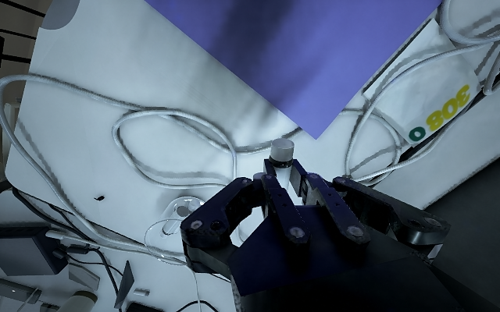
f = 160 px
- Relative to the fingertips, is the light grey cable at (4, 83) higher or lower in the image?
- Higher
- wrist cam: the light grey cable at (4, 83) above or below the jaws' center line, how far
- 0.084m up
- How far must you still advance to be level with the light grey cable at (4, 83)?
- Approx. 0.117m
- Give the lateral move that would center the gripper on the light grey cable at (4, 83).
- 0.388m left
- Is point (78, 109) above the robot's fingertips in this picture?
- Yes
